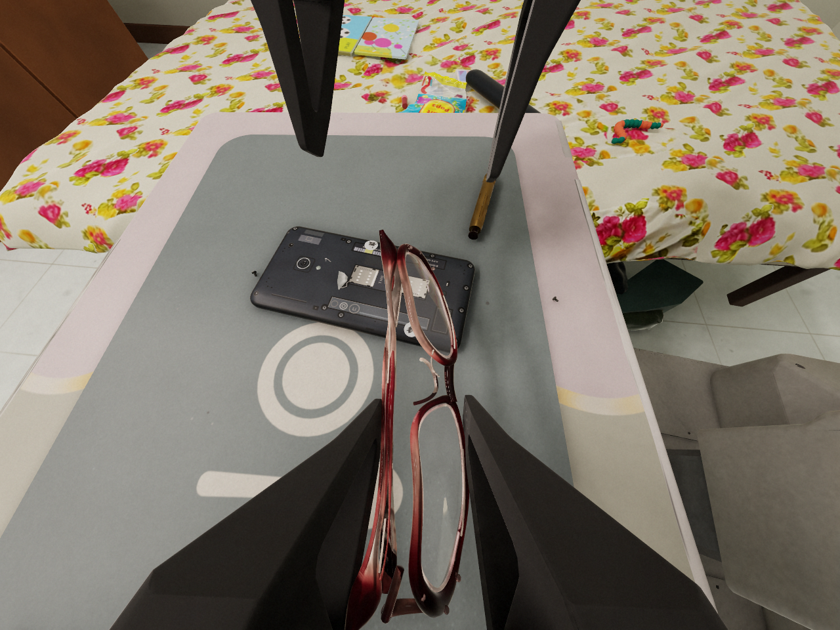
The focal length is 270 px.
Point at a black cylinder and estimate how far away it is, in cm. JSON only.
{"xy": [492, 86], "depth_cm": 59.9}
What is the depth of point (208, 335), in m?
0.19
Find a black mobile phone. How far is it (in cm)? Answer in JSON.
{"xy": [294, 273], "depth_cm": 20.0}
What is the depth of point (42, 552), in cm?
13.8
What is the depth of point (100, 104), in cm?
66.8
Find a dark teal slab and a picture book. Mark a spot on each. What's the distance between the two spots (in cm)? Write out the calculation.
Dark teal slab: pixel (671, 290), depth ~ 77.7 cm
Picture book: pixel (381, 31), depth ~ 81.6 cm
Difference in the image plane ~ 113.2 cm
Depth difference = 81.6 - 77.7 = 3.9 cm
Total distance = sqrt(difference in the image plane**2 + depth difference**2) = sqrt(113.2**2 + 3.9**2) = 113.3 cm
